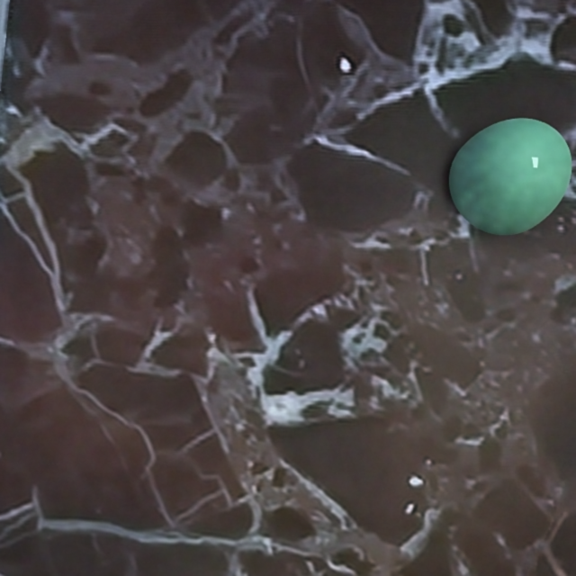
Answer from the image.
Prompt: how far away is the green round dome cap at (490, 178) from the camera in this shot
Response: 346 millimeters.

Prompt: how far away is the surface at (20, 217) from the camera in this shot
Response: 391 millimeters.

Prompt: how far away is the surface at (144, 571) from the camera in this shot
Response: 372 millimeters.

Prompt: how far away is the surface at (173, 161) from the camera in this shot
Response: 393 millimeters.

